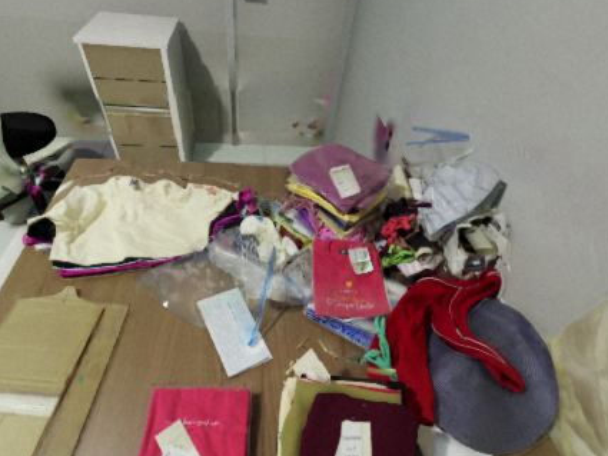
Looking at the picture, what's the actual width of the folded pinkish-red shirt at pixel (344, 285)? (in cm) Number only.
Answer: 18.9
Give the depth of the red garment relative to the camera. (in cm) Number only.
Answer: 75.2
If you stretched a string from the brown cardboard sheet at pixel (92, 360) straight to the red garment at pixel (405, 348), how long would it be? (in cm) Number only.
Answer: 67.7
Which of the folded pinkish-red shirt at pixel (344, 285) and the brown cardboard sheet at pixel (92, 360) is the camera farther from?
Answer: folded pinkish-red shirt
